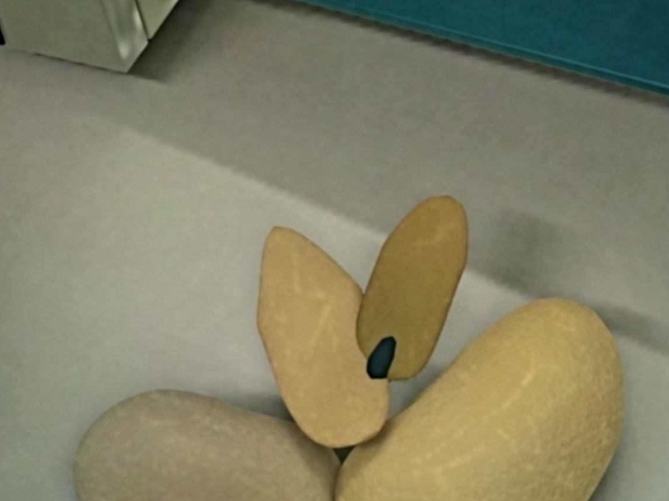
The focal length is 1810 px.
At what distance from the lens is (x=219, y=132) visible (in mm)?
443

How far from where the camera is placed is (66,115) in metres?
0.449

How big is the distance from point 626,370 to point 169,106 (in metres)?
0.132

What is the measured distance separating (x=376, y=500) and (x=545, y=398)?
3.9cm

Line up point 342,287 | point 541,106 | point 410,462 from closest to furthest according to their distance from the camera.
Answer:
point 410,462, point 342,287, point 541,106

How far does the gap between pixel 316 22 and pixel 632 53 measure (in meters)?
0.111

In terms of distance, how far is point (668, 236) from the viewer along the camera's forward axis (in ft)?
1.371

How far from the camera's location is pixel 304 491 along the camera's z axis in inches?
13.80

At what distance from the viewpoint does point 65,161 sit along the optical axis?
0.441 meters

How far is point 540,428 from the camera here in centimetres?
34.9

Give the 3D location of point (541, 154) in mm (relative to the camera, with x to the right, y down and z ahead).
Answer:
(50, -23, 433)

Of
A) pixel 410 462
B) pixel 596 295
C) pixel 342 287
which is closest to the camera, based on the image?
pixel 410 462

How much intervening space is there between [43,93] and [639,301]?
0.516 ft

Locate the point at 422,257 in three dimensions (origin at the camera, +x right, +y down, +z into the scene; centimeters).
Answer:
(1.8, 0.1, 36.8)

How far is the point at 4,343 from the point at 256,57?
9.8 cm

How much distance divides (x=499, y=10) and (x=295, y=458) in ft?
0.348

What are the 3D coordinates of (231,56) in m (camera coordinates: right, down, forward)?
(-0.026, -0.049, 0.456)

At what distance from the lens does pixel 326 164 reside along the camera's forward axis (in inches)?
17.14

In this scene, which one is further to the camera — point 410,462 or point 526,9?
point 526,9

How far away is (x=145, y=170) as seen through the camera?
1.437 feet

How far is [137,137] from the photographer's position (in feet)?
1.455

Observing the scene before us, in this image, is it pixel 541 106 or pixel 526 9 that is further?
pixel 541 106
